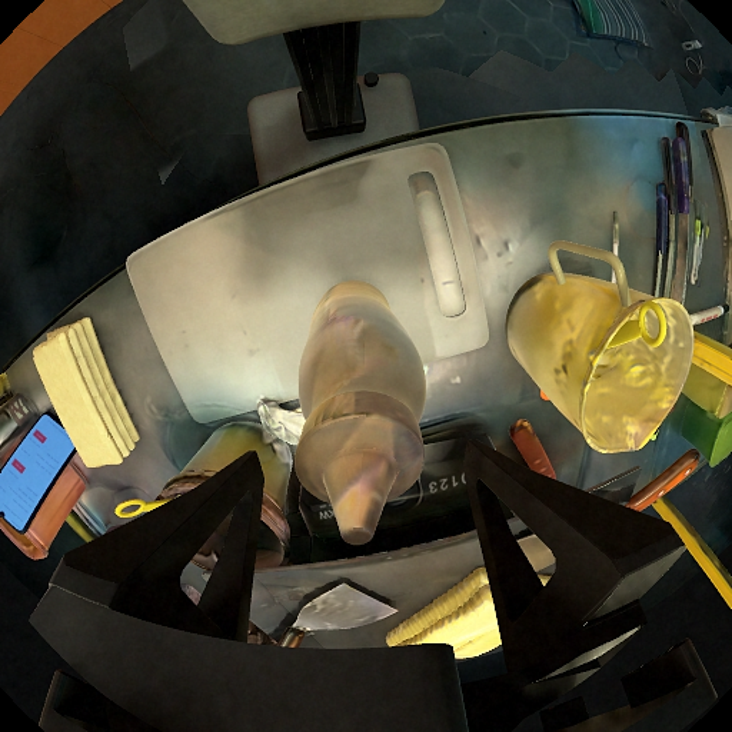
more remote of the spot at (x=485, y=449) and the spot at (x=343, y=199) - The spot at (x=343, y=199).
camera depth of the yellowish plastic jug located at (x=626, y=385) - 257 mm.
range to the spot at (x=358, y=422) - 99 mm.
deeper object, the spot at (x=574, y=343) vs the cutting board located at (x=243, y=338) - The cutting board located at (x=243, y=338).
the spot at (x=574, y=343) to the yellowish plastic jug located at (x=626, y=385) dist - 121 mm.
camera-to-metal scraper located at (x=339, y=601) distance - 267 mm.
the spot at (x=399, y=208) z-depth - 266 mm.
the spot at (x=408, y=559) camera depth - 261 mm.
